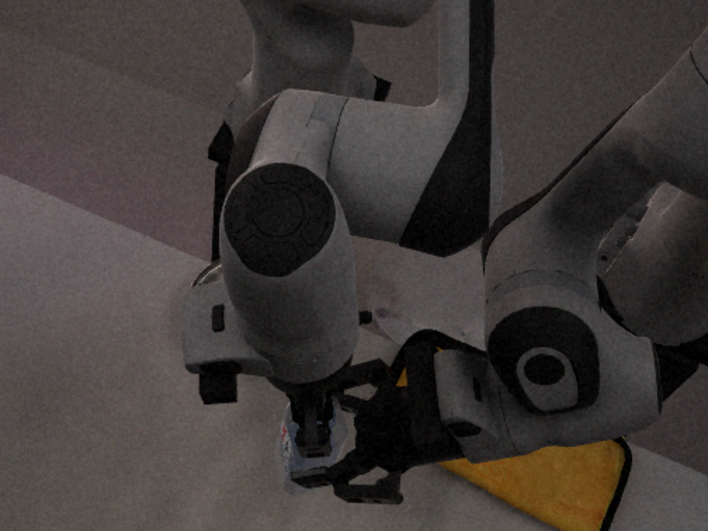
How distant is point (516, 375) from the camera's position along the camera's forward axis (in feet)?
2.868

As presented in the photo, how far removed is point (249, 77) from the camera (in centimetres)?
128.9

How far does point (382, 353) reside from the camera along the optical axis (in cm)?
126.6

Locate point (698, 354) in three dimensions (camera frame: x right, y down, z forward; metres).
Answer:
(0.413, 0.107, 1.307)

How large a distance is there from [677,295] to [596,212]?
36.1 centimetres

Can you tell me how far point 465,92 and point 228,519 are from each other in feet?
2.024

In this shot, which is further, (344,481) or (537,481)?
(537,481)

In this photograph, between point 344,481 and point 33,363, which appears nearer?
point 344,481

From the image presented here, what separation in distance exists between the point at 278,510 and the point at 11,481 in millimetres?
284

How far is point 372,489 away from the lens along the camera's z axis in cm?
98.0

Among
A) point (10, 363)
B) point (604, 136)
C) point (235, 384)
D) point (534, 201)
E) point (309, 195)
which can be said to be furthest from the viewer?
point (10, 363)

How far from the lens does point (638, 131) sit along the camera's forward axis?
0.786m

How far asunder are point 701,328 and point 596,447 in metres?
0.201

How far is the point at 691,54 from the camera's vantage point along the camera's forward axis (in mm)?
746

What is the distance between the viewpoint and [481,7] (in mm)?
707

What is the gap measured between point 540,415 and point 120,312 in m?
0.548

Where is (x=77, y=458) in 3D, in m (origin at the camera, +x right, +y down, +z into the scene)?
(-0.297, 0.208, 1.158)

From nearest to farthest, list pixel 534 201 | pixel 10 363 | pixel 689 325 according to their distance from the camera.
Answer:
pixel 534 201, pixel 10 363, pixel 689 325

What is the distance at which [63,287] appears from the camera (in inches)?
49.20

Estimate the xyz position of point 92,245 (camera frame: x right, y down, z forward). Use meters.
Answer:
(-0.312, -0.024, 1.280)

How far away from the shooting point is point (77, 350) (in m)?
1.216

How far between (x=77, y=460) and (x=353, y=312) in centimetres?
52.8

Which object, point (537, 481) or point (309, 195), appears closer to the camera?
point (309, 195)
